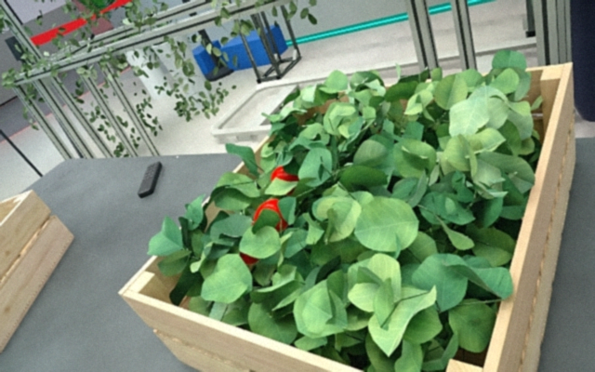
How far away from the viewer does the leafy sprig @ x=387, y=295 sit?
around 11.2 inches

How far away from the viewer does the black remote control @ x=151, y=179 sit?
around 39.5 inches

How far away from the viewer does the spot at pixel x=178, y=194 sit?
around 36.3 inches

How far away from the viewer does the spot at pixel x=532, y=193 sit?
around 14.0 inches

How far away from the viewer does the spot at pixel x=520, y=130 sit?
around 18.5 inches

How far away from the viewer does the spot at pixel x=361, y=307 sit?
around 11.6 inches

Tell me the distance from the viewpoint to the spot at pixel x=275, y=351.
around 13.0 inches

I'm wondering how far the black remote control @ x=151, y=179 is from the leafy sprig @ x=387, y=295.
around 32.6 inches

